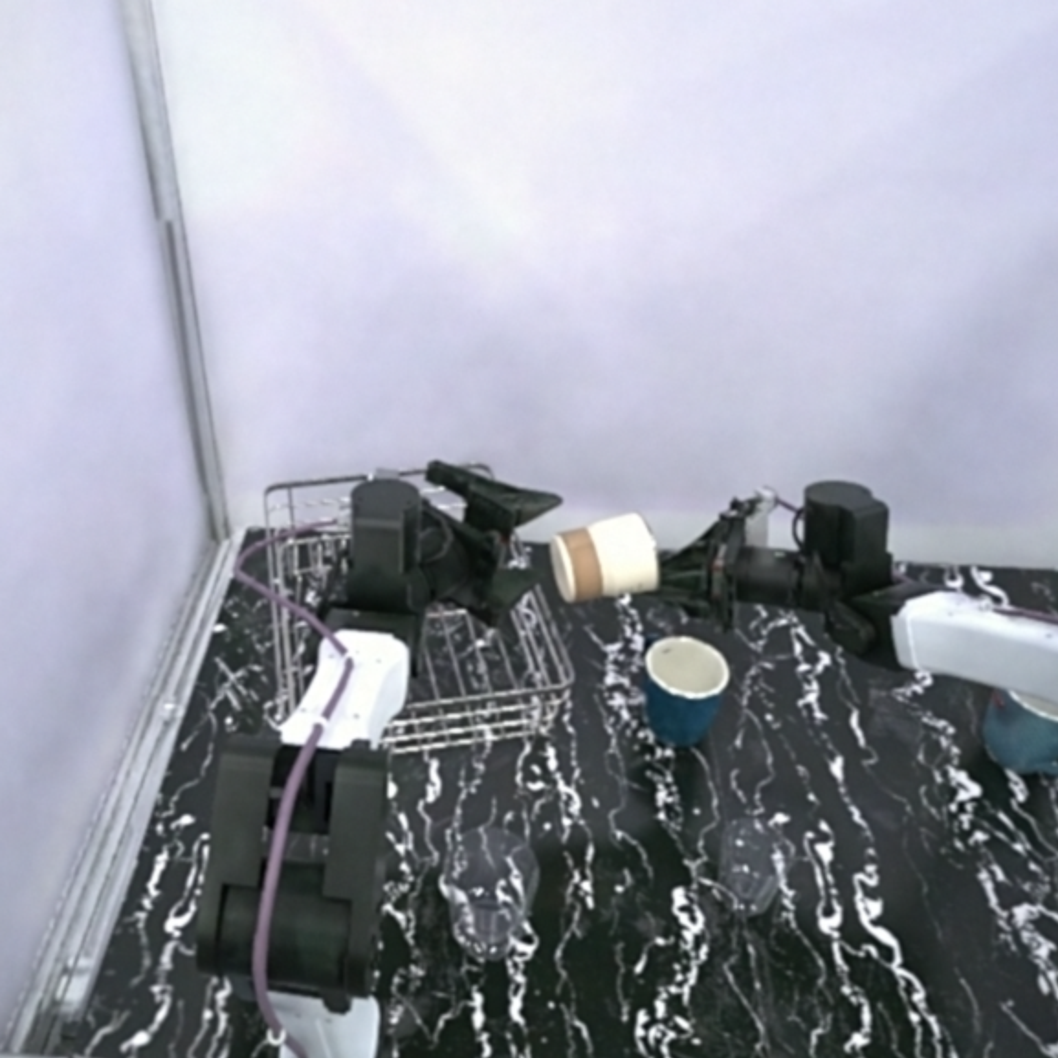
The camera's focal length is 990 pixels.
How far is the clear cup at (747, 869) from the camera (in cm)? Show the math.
Real span ≈ 8.8 cm
Opposite edges: (728, 907), (770, 824)
Span in the image = √((770 − 728)² + (907 − 824)²) = 93 px
Depth = focal length × real span ÷ span in the image = 990 × 8.8 ÷ 93 = 93.7 cm
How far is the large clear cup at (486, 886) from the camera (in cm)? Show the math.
Real span ≈ 11.6 cm
Opposite edges: (470, 955), (501, 828)
Span in the image = √((501 − 470)² + (955 − 828)²) = 131 px
Depth = focal length × real span ÷ span in the image = 990 × 11.6 ÷ 131 = 87.7 cm
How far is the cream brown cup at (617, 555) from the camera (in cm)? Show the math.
Real span ≈ 10.5 cm
Opposite edges: (553, 569), (656, 548)
Span in the image = √((656 − 553)² + (569 − 548)²) = 105 px
Depth = focal length × real span ÷ span in the image = 990 × 10.5 ÷ 105 = 99.0 cm
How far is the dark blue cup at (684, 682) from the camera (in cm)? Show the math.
Real span ≈ 11.5 cm
Opposite edges: (684, 638), (684, 746)
Span in the image = 746 − 638 = 108 px
Depth = focal length × real span ÷ span in the image = 990 × 11.5 ÷ 108 = 105.4 cm
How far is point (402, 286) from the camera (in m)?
1.233
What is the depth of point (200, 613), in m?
1.329
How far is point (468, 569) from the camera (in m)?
0.866
